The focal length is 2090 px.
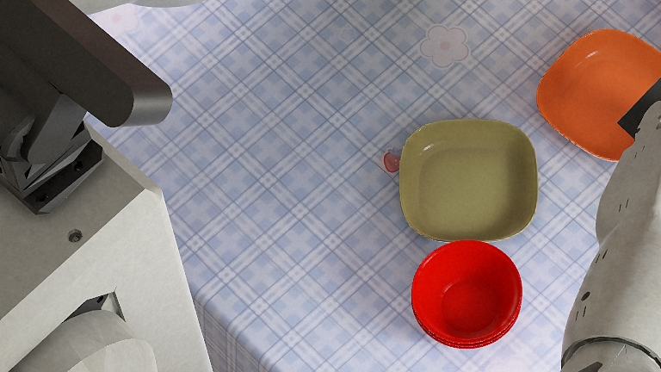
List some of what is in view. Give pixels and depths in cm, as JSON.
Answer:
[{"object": "green square dish", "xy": [446, 201], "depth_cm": 221.1}, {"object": "red bowl", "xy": [472, 302], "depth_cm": 213.4}]

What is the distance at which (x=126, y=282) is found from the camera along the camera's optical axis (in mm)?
1414

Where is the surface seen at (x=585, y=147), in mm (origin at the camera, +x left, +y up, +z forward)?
(-271, 41, 2216)

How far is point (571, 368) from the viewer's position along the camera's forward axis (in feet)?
5.687

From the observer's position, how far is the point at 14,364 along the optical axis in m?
1.362

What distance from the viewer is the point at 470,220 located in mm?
2200

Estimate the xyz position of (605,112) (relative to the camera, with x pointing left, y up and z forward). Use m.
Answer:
(-0.295, 0.079, 2.239)

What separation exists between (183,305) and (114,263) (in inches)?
5.58

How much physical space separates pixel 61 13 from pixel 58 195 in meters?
0.123

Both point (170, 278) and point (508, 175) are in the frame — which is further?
point (508, 175)

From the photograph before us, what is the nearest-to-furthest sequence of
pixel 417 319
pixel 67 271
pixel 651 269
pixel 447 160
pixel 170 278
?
pixel 67 271
pixel 170 278
pixel 651 269
pixel 417 319
pixel 447 160

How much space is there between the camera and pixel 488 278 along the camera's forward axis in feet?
7.012

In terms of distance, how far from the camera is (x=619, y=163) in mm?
1947

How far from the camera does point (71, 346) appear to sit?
1375 mm

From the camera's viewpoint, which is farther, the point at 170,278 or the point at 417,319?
the point at 417,319

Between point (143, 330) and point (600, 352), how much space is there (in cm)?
42.7

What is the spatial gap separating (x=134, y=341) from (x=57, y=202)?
0.115 metres

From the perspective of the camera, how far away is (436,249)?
2.117m
